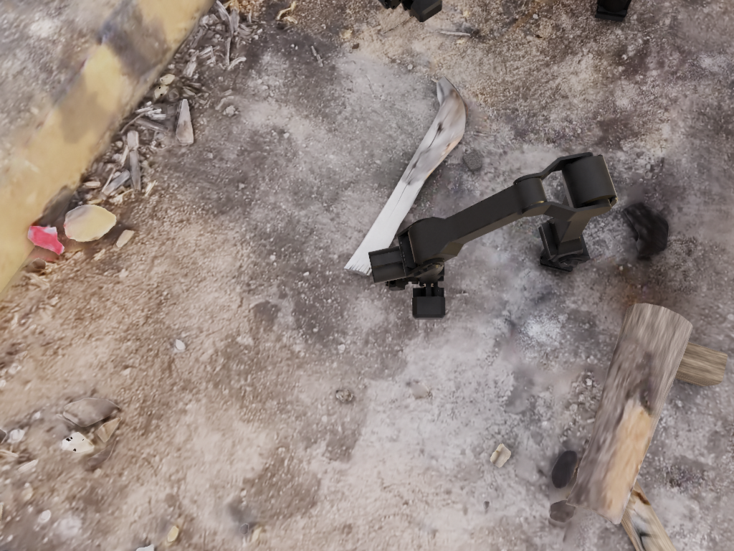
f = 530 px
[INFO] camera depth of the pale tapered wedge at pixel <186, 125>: 1267 millimeters
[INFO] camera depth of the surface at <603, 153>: 1152 millimeters
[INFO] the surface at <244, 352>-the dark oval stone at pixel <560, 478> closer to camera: the dark oval stone at pixel <560, 478>
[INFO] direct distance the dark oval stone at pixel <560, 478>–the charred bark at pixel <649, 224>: 538 millimeters
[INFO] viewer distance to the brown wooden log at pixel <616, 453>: 861 millimeters
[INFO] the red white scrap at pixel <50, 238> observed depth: 1196 millimeters
